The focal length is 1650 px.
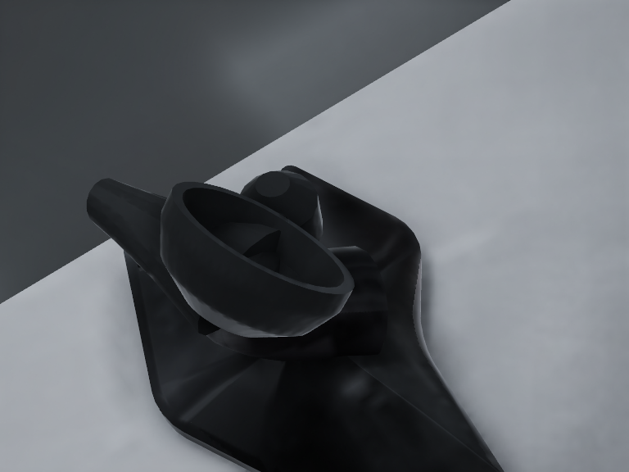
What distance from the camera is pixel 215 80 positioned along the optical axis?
172.3 centimetres

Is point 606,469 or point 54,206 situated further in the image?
point 54,206

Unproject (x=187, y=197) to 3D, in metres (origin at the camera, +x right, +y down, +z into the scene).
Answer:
(-0.035, -0.010, 0.454)

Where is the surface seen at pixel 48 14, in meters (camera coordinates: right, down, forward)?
(-0.293, -0.244, 1.819)

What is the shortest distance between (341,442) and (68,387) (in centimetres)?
11.4

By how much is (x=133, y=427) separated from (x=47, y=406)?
3.6cm

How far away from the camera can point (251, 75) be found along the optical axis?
1722 mm

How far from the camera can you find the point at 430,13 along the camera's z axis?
174.8 centimetres

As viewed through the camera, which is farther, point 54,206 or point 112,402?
point 54,206

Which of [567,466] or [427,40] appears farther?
[427,40]

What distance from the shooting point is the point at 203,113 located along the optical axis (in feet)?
5.563

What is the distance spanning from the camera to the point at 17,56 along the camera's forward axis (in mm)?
1782

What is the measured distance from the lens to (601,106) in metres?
0.677

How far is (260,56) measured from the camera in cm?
173.8

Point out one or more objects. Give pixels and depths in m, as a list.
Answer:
- black scanner stand (321,277): 0.467 m

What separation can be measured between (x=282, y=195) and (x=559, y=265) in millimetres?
179

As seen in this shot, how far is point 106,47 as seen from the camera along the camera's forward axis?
1775mm

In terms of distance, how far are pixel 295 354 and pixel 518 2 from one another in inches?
9.09
